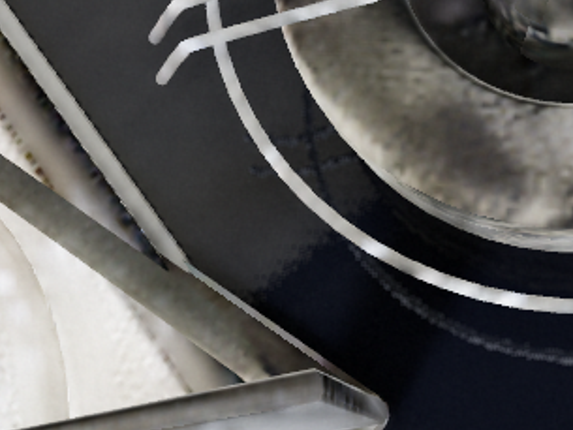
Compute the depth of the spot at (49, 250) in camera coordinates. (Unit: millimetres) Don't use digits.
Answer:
Two hundred forty-six millimetres.
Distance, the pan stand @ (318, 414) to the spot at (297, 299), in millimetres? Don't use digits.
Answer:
Fifty-six millimetres.
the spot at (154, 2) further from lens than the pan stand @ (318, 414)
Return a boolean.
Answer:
True
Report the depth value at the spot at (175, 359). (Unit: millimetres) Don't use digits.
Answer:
Two hundred thirty millimetres.
